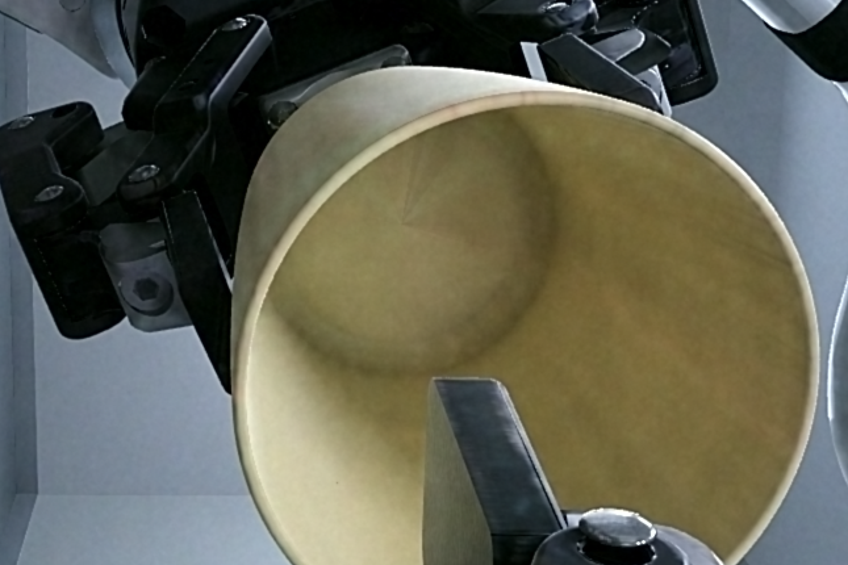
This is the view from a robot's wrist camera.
Specify the displacement of the fingertips to the surface at x=359, y=113, resolved along the gripper's left-right, up-down and forward-back axes. [centimetres] Reply in plain English. 2.0cm to the right, 2.7cm up and 5.4cm forward in the hand's frame.
